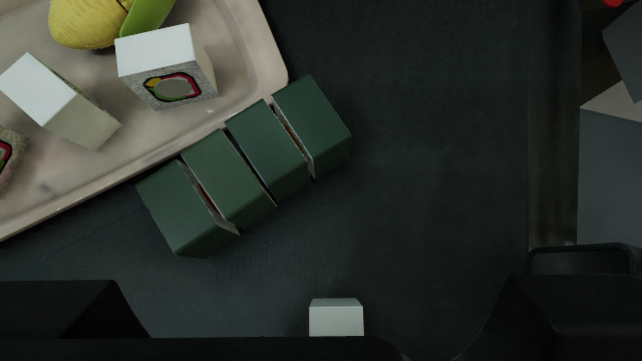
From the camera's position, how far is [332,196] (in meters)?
0.183

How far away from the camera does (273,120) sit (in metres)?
0.153

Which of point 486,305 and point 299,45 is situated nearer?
point 486,305

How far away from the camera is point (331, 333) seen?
13.1cm

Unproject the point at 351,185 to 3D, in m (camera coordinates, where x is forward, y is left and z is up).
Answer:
(0.184, -0.017, -0.002)

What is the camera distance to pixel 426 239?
0.177 meters

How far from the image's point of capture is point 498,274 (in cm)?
17.2

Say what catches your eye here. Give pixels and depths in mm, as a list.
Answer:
- white block (172, 59): 161 mm
- green block (292, 174): 152 mm

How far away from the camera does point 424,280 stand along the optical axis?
0.563 feet

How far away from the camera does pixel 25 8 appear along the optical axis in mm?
212

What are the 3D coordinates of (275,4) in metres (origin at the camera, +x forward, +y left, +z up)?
(0.213, 0.029, 0.110)

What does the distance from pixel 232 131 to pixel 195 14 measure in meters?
0.106

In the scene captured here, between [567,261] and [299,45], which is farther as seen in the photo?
[299,45]

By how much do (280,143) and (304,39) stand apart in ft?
0.294

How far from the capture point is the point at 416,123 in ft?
0.631

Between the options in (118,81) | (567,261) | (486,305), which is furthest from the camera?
(118,81)

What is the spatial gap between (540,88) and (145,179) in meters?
0.215

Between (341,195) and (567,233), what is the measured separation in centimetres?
11.9
